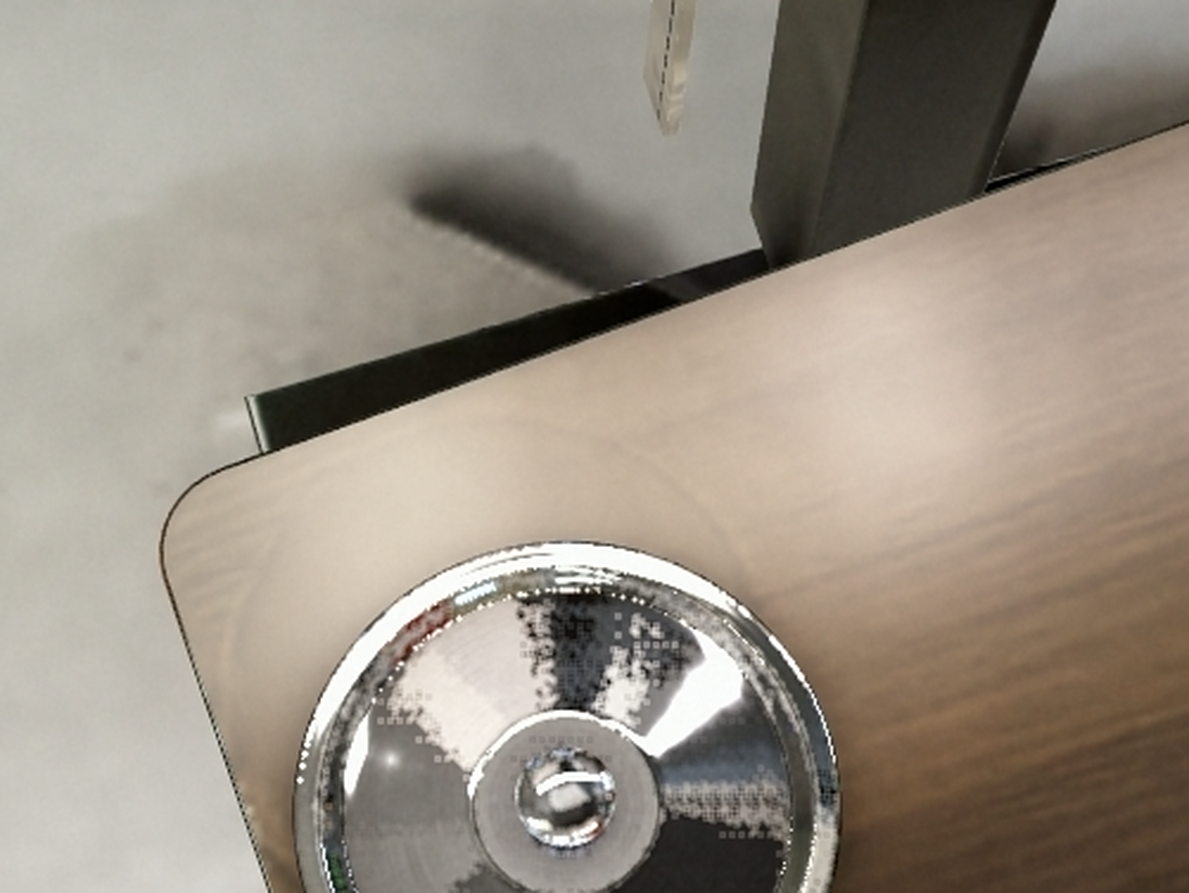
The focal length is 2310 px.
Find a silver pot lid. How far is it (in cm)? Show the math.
Pixel: (539, 732)
Edges: (294, 783), (840, 783)
Size in the image = 840 − 294 = 546 px
Physical size ≈ 9.8 cm
Depth = focal length × physical size ÷ size in the image = 2310 × 9.8 ÷ 546 = 41.5 cm
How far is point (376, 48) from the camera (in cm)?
125.3
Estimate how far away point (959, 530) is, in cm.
42.8
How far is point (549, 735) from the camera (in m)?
0.42
